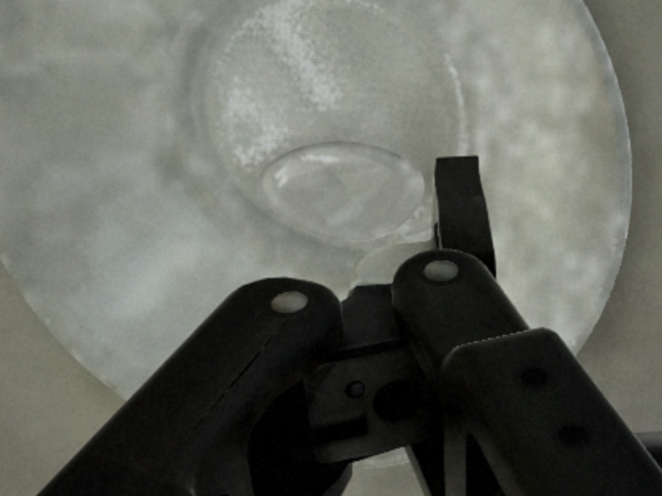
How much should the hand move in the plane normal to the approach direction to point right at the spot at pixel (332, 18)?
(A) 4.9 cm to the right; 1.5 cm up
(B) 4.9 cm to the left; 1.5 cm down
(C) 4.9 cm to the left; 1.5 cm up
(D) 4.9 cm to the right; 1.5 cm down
C

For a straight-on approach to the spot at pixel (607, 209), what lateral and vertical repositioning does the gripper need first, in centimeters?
0.5 cm to the right; 0.7 cm down.

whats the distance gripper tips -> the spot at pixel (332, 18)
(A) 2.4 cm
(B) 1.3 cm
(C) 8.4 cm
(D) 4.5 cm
C

